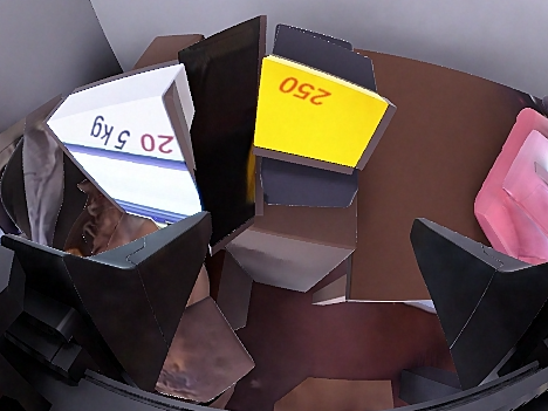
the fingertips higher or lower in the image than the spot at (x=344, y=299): higher
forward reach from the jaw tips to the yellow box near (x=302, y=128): 0.19m
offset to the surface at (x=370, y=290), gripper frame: 0.13m to the right; 0.27m down; 0.23m forward
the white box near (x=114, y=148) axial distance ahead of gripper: 0.12m
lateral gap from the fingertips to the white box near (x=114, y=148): 0.18m to the left
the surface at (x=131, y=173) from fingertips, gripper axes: 0.18m to the left; 0.03m down; 0.14m forward
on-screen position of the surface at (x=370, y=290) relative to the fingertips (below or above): below
